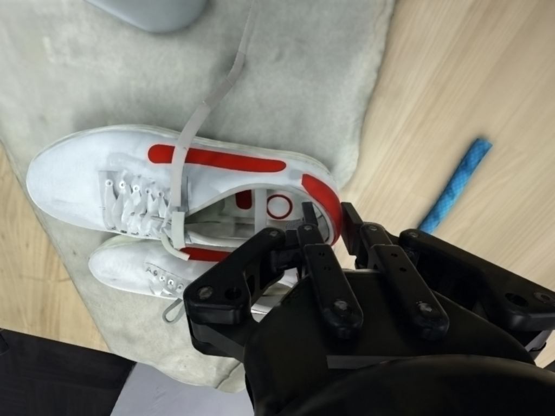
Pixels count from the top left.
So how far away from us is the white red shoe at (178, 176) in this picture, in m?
About 0.140 metres
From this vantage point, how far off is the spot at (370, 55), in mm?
About 188 millimetres
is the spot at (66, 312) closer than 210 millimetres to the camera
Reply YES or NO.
NO
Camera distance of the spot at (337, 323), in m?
About 0.066 metres
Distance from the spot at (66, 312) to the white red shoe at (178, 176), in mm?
About 328 millimetres
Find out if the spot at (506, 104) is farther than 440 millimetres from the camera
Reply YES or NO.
NO
